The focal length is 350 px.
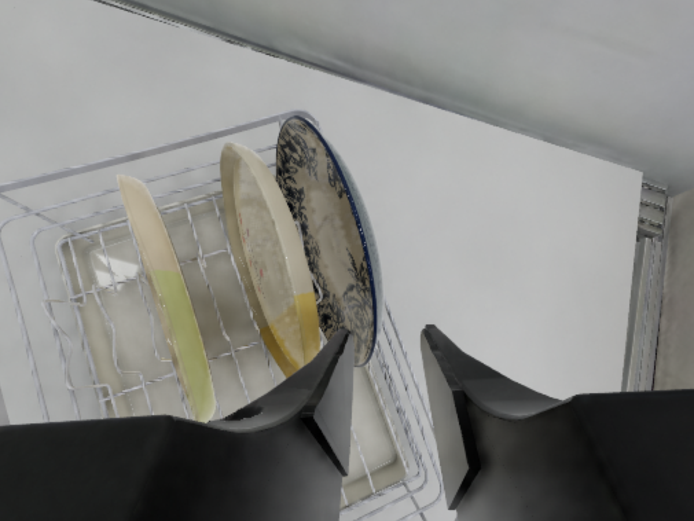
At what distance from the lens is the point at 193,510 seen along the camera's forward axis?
1.40 inches

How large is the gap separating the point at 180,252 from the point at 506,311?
1.410 ft

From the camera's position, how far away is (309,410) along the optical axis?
0.242ft

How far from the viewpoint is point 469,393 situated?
73 millimetres

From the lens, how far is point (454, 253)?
1.564ft

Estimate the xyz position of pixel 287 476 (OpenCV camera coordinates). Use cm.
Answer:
(-1.0, 3.9, 6.3)

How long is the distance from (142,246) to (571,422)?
0.24m

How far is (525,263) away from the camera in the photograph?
0.48 m

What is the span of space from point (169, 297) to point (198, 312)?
0.23m

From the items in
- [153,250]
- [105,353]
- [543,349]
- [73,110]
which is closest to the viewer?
[153,250]

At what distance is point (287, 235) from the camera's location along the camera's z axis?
0.22 m

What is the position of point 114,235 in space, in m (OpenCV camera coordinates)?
(-0.266, -0.028, 0.434)

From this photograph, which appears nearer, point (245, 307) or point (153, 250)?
point (153, 250)

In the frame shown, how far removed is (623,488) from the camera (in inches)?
0.95

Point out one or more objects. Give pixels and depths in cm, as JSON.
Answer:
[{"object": "beige plate", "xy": [176, 325], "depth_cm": 21.8}]

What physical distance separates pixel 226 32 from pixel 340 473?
60.8cm

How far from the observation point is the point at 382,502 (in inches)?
16.21

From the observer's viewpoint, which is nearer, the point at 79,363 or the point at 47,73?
the point at 79,363
